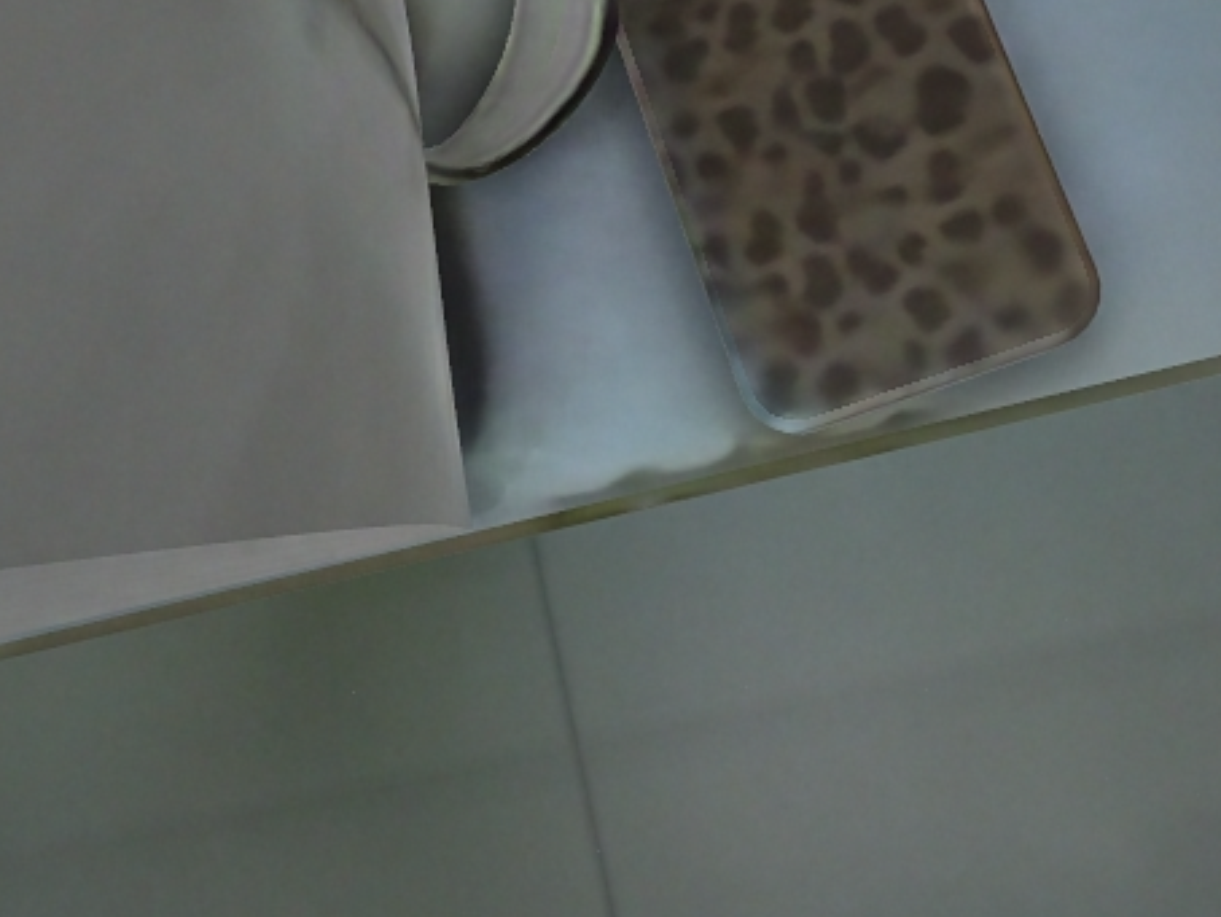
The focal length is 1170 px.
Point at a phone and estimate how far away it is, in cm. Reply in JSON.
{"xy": [773, 57], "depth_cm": 25.0}
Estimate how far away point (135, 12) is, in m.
0.117
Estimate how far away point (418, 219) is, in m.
0.195
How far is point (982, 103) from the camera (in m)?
0.239
